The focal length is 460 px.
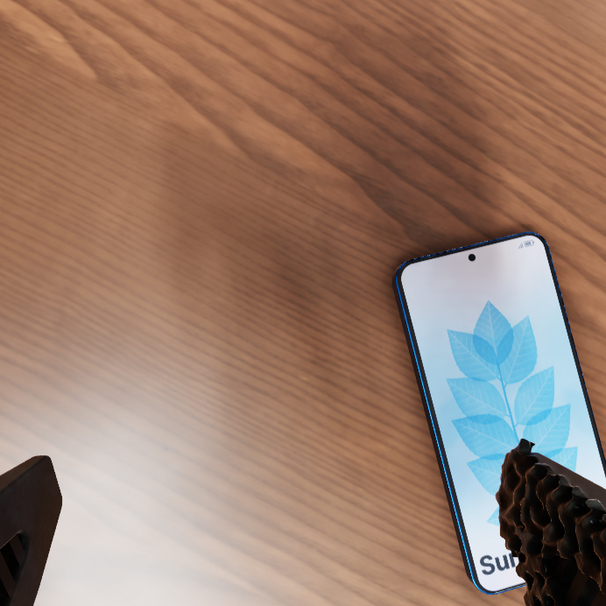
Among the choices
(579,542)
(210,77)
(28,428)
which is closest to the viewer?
(579,542)

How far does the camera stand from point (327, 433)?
21.2 cm

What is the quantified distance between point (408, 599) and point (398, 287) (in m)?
0.145

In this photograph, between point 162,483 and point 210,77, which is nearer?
point 162,483

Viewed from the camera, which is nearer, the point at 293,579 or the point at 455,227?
the point at 293,579

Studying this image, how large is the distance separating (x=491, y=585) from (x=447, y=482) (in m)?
0.051

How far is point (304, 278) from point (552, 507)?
15.6 cm

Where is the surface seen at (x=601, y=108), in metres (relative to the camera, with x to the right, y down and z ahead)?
(0.151, -0.098, 0.251)

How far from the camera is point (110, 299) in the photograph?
8.17 inches

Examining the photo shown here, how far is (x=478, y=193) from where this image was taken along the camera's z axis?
237mm

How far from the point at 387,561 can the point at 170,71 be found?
0.250m

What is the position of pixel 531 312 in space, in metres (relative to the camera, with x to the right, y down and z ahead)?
(0.106, 0.005, 0.222)

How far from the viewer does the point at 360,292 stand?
223mm

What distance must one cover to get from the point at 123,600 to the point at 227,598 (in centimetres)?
4.5

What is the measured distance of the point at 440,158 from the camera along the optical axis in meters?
0.236

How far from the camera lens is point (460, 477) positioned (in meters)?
0.209

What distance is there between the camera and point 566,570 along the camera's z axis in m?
0.076

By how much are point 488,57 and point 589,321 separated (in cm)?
14.1

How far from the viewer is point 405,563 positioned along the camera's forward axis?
209 millimetres

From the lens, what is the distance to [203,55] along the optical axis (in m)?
0.228

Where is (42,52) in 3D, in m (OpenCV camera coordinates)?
(-0.120, -0.114, 0.218)

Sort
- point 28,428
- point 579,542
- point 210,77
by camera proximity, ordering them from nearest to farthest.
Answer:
point 579,542 < point 28,428 < point 210,77

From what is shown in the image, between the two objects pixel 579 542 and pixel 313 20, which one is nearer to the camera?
pixel 579 542
